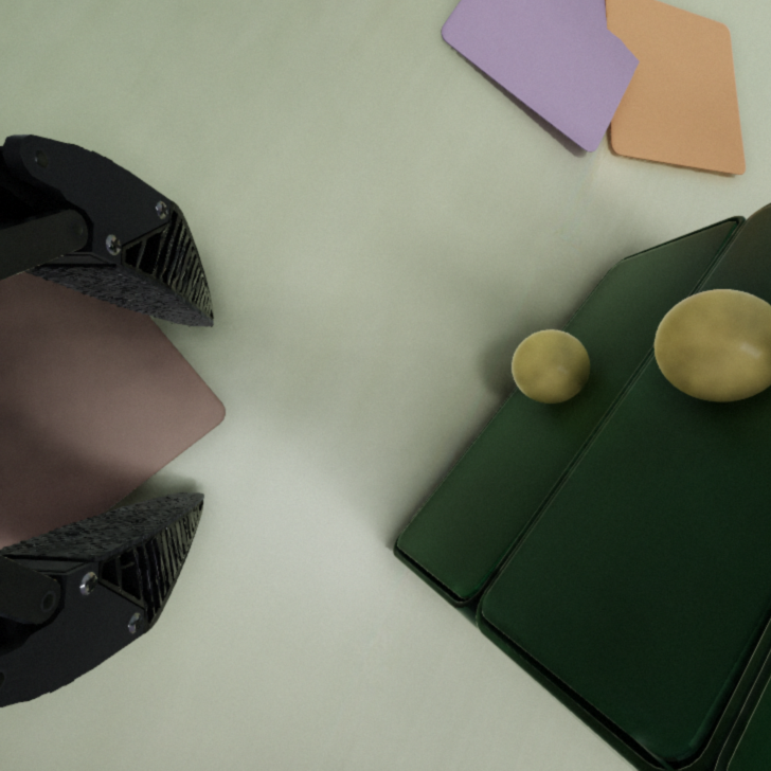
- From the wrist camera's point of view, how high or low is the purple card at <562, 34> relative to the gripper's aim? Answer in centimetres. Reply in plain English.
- On the wrist cam picture, the purple card at <562, 34> is away from where the fingers aim, vertically, by 19.7 cm up.
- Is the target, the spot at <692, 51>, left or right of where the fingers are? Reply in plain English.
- Horizontally, the spot at <692, 51> is offset from the gripper to the right.
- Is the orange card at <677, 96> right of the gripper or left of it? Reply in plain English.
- In the photo, the orange card at <677, 96> is found to the right of the gripper.
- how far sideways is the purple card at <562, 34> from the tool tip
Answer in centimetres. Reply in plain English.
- The side offset from the fingertips to the purple card at <562, 34> works out to 15.5 cm right.
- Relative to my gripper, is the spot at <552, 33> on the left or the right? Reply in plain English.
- The lateral correction needed for the spot at <552, 33> is to the right.
